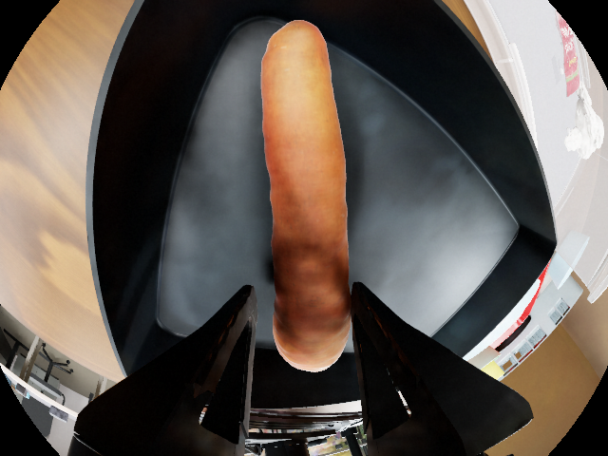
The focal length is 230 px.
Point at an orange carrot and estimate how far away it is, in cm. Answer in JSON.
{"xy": [299, 309], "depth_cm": 8.0}
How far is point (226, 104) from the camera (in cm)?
6.5
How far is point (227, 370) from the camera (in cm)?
7.1
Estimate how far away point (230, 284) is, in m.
0.11
